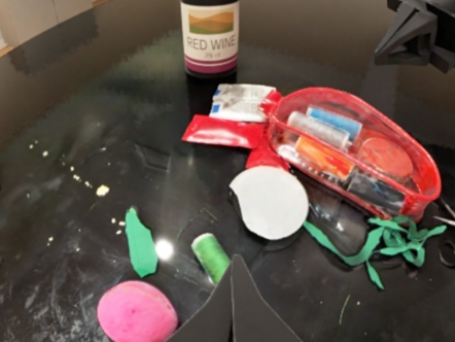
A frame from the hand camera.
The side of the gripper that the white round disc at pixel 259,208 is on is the right.
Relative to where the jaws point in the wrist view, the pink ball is 4.8 centimeters down.
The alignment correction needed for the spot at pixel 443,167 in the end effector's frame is 22.0 centimeters right and 3.0 centimeters down.
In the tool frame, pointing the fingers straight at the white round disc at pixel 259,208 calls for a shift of 1.6 centimeters right and 3.9 centimeters down.
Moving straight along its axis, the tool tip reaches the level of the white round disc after 10.6 centimeters.
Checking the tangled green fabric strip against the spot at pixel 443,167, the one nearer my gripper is the tangled green fabric strip.
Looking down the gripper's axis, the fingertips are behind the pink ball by 1.2 centimeters.
